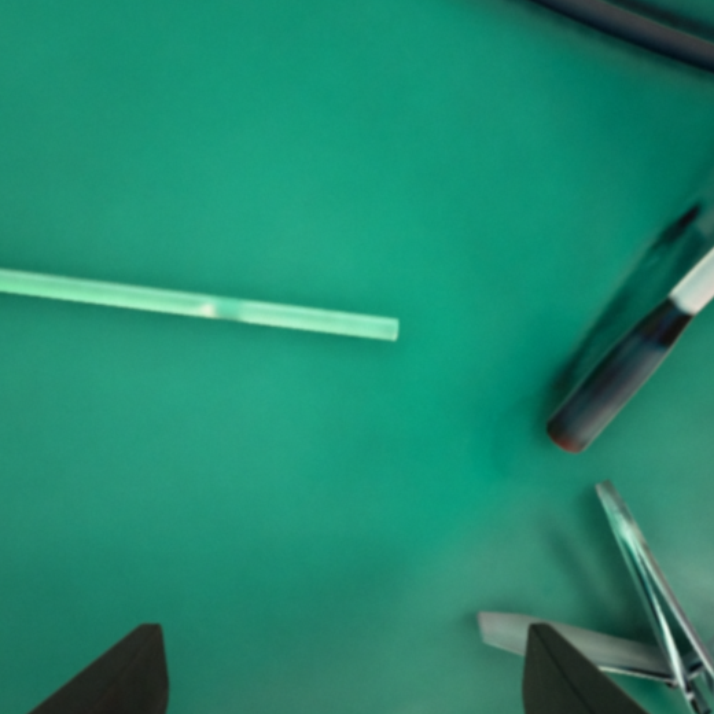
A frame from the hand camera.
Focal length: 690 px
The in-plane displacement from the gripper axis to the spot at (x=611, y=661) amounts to 5.3 cm right and 3.0 cm down.
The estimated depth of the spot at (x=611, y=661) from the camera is 14.1 cm.
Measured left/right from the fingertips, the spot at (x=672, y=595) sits 6.3 cm right.
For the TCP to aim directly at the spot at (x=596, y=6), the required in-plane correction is 3.8 cm right and 9.1 cm up.
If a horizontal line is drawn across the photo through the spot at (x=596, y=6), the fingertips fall below it.
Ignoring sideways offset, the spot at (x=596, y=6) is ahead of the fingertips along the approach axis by 3.5 cm.
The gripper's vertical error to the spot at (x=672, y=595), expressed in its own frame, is 1.3 cm down.
